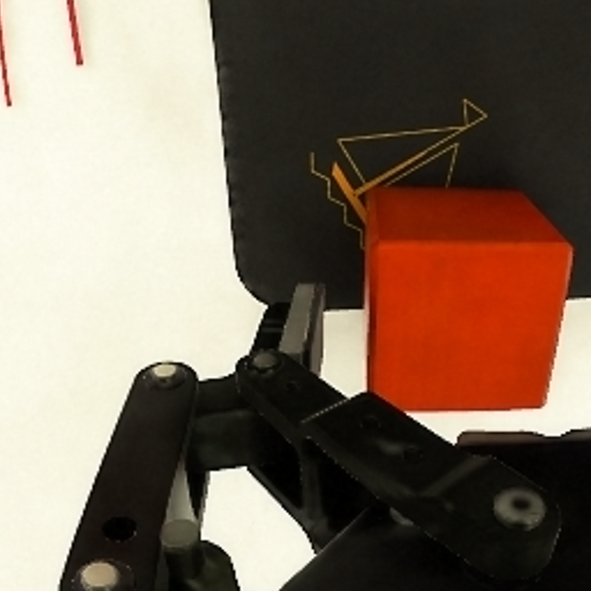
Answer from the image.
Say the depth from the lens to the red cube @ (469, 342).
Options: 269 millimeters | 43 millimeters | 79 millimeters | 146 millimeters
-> 146 millimeters
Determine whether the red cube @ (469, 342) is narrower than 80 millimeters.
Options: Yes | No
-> Yes
